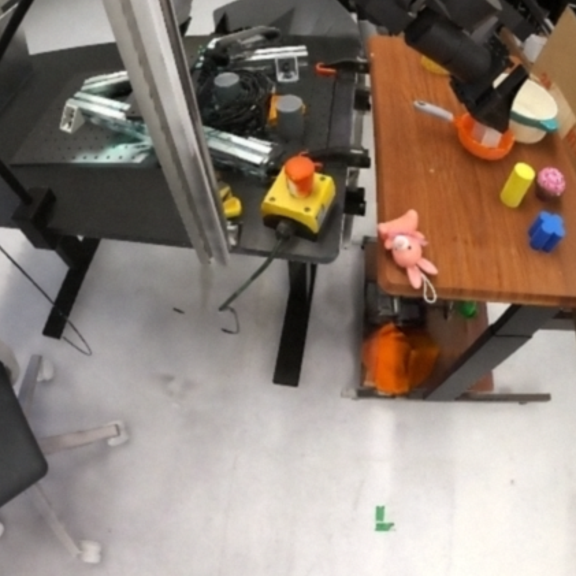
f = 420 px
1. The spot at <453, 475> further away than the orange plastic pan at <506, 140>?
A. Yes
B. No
A
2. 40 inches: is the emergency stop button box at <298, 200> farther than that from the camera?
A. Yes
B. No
B
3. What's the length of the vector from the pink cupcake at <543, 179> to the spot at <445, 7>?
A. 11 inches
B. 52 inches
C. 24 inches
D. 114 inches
A
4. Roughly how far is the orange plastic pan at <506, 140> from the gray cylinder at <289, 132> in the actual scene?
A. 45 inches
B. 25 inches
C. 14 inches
C
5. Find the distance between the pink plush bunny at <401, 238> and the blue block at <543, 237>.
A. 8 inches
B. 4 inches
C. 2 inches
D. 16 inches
A
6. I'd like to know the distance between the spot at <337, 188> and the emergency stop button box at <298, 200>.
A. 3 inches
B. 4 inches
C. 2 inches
B
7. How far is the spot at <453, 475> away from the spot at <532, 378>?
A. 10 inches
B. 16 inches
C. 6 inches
B
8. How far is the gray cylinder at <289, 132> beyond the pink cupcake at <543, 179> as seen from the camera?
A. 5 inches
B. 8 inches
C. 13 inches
A
